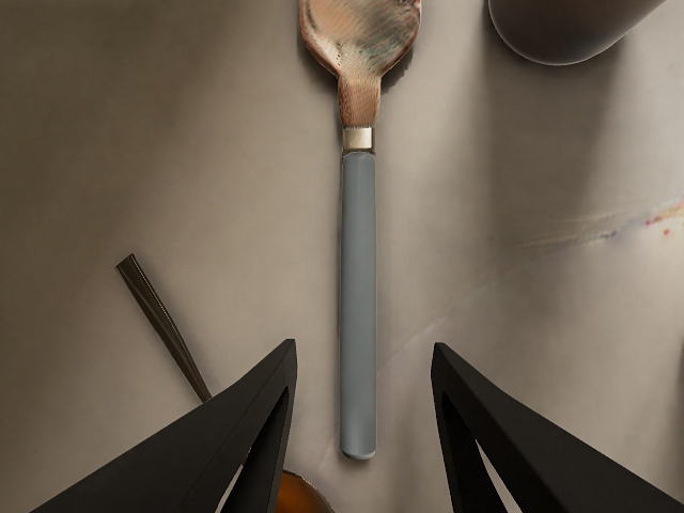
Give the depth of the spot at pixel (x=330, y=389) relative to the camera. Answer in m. ~0.154m
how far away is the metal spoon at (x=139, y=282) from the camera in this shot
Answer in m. ~0.153m
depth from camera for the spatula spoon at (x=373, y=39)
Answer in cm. ~14.6cm
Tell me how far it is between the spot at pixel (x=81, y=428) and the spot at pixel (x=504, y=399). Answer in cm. ~18.4cm
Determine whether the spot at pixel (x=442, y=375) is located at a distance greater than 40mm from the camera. yes
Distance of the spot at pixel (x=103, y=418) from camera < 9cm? no
